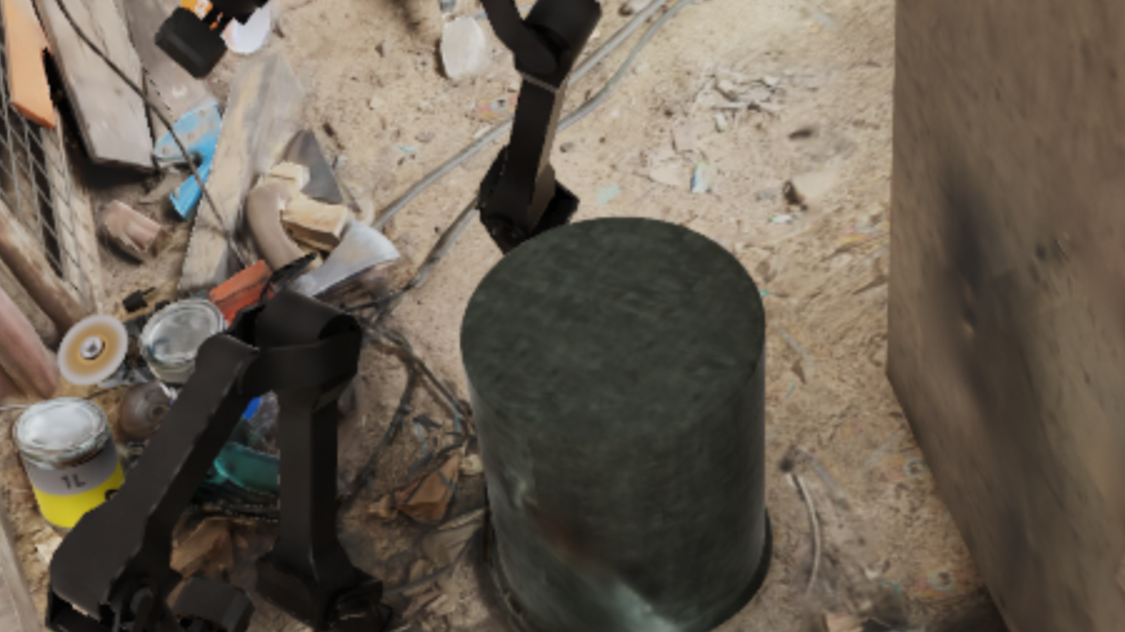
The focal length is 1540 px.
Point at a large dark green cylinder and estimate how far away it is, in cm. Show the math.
Position in the image: (606, 540)
Endpoints: (480, 456), (764, 413)
Size in pixels = sqrt((764 - 480)**2 + (456 - 413)**2) = 287 px
Actual size ~ 24.3 cm
Depth = focal length * actual size / size in pixels = 1540 * 24.3 / 287 = 130.4 cm
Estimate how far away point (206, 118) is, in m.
1.93
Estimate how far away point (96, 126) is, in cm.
188.2
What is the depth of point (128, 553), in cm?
111.0
